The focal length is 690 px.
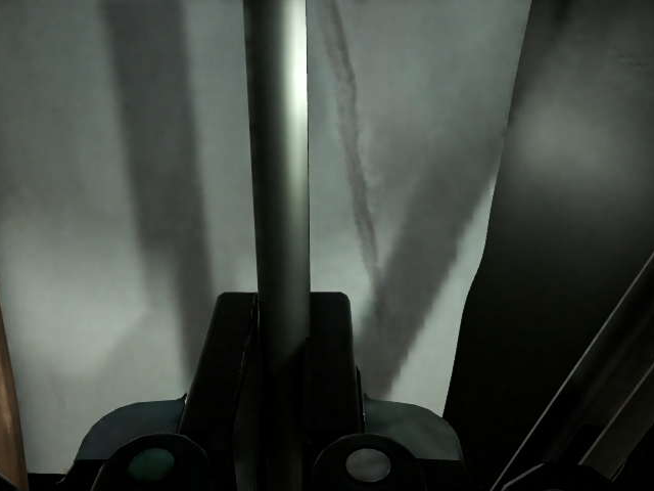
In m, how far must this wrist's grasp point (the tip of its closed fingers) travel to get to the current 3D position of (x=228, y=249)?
0.048

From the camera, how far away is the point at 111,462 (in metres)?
0.073

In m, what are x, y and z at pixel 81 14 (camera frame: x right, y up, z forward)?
(-0.049, 0.046, 0.138)

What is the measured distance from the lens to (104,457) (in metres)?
0.082

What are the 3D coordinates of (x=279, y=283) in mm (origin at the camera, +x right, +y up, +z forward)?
(-6, -5, 94)

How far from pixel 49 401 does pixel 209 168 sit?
0.257 feet

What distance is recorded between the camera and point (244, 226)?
0.158 metres

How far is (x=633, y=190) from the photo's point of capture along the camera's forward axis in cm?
15.7

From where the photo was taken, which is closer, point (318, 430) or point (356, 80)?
point (318, 430)

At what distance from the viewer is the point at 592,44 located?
0.472 ft

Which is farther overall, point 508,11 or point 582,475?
point 508,11

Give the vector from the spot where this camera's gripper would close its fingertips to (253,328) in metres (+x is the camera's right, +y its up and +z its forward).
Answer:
(-0.003, 0.004, -0.017)

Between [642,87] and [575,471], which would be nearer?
[575,471]

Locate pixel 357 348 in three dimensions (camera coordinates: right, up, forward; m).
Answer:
(0.007, -0.026, 0.172)

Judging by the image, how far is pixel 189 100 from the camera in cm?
14.6

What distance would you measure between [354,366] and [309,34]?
0.075 metres

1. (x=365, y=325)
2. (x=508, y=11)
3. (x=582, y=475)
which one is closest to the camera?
(x=582, y=475)

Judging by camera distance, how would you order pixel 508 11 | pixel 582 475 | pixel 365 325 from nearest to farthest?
pixel 582 475 → pixel 508 11 → pixel 365 325

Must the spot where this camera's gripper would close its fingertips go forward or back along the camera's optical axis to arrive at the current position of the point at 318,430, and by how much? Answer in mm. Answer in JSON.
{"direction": "back", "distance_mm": 37}

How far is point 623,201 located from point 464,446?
0.254 ft

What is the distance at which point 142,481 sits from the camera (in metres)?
0.070

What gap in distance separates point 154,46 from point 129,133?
0.77 inches

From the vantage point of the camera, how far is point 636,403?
0.347 feet

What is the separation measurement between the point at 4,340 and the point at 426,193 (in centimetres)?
10.7

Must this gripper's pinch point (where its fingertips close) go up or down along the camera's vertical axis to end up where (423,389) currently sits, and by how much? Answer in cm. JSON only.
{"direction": "down", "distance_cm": 2.0}

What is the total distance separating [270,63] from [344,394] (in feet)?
0.136

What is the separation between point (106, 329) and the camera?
16.9 centimetres
